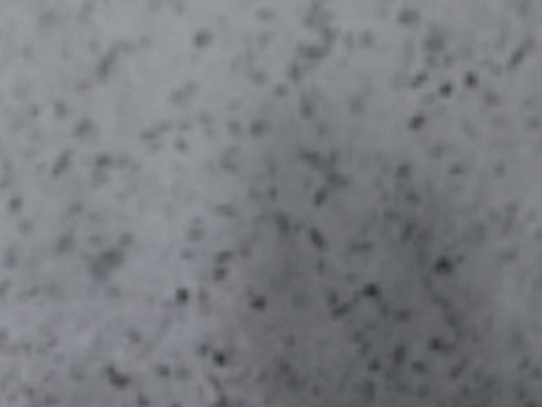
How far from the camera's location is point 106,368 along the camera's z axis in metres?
0.239

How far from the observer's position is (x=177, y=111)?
238mm

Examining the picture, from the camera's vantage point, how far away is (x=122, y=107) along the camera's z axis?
0.238 metres

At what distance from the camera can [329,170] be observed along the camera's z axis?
0.240 m

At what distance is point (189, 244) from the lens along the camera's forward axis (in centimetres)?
23.9

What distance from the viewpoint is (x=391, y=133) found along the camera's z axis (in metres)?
0.241

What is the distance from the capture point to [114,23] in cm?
23.7

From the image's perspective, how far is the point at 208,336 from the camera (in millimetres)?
240
